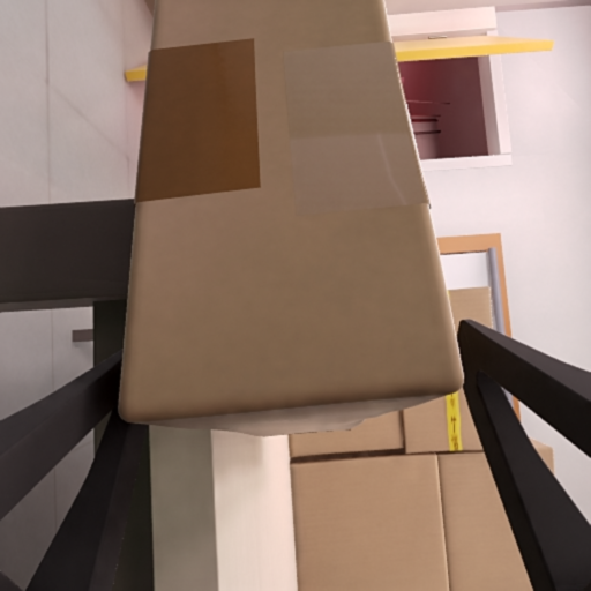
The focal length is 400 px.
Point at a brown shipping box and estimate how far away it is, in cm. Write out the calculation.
Location: (312, 206)
Opposite edges: (135, 218), (431, 218)
Size in the image = 431 - 135 = 296 px
Physical size ~ 6.8 cm
Depth = focal length * physical size / size in the image = 400 * 6.8 / 296 = 9.2 cm
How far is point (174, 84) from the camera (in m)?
0.107
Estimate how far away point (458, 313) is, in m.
0.632
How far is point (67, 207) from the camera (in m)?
0.163
